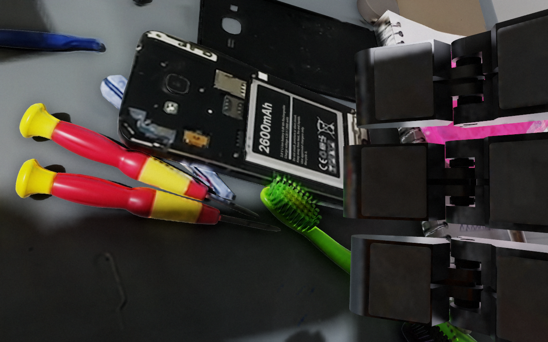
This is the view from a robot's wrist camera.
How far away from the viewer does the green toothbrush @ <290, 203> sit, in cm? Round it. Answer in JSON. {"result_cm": 20}
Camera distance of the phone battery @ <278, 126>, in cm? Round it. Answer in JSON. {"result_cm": 22}
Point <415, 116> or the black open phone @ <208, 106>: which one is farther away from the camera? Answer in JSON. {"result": "black open phone @ <208, 106>"}
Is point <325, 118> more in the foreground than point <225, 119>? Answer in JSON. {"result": false}
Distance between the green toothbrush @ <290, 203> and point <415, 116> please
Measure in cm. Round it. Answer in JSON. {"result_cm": 8}
